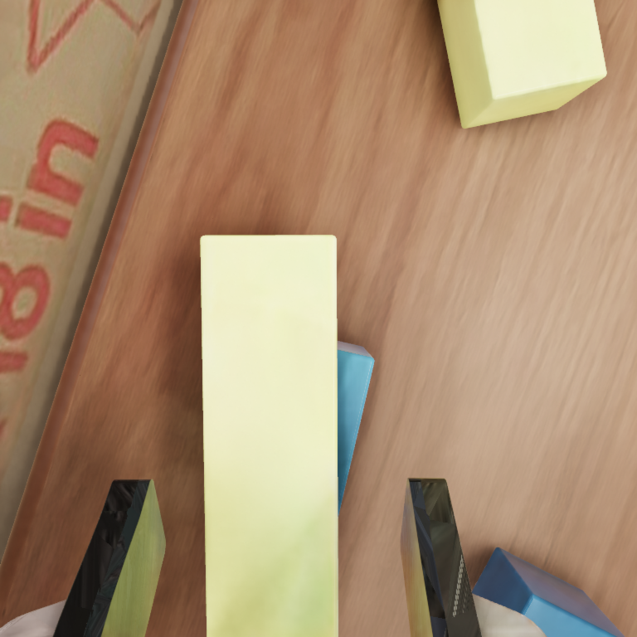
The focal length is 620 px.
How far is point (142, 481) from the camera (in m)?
0.116
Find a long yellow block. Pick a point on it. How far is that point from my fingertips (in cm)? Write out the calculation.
Where the fingertips would meet: pixel (282, 498), depth ≈ 12.6 cm
Long yellow block: pixel (276, 437), depth ≈ 13.5 cm
Ahead = object depth - fingertip depth = 13.5 - 12.6 = 0.9 cm
Right of the fingertips ≈ -0.2 cm
Down from the fingertips ≈ -1.1 cm
Straight-line distance = √(ahead² + right² + down²) = √(0.9² + (-0.2)² + (-1.1)²) = 1.4 cm
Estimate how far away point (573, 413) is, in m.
0.182
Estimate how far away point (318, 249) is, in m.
0.134
